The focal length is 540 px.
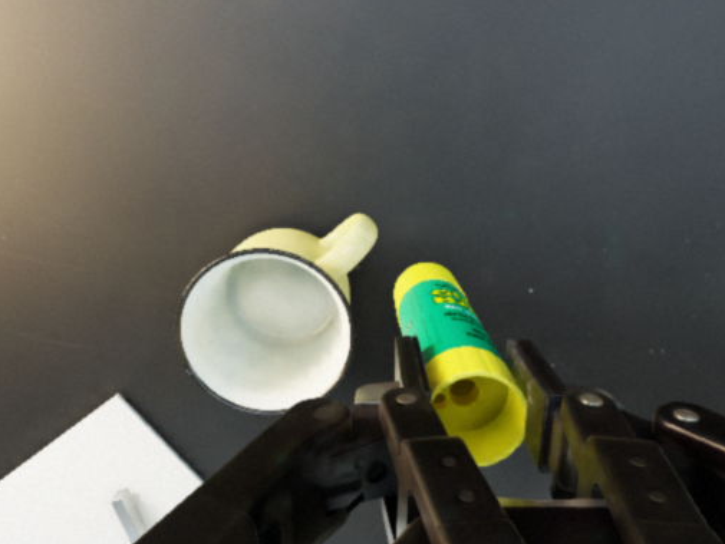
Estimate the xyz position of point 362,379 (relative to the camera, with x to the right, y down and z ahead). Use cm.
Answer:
(0.0, 7.8, 39.0)

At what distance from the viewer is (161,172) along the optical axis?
350mm

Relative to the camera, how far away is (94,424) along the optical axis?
15.50 inches

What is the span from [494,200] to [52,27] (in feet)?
0.967

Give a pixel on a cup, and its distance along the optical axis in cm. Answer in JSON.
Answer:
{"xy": [297, 332], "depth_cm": 37.2}

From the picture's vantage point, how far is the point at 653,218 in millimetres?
360

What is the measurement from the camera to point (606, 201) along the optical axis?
356 mm

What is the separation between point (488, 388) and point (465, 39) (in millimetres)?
245

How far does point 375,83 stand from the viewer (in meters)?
0.336

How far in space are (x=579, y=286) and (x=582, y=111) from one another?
0.381ft

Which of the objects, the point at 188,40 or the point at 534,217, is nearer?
the point at 188,40

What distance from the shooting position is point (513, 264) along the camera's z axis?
1.206 ft

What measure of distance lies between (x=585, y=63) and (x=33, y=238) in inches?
14.76

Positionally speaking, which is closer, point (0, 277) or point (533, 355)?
point (533, 355)

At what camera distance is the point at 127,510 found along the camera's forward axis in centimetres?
39.9

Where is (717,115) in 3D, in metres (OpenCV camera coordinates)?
(0.225, -0.099, 0.342)

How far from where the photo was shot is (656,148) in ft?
1.139

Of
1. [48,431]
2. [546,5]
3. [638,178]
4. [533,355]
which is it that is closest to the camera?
[533,355]
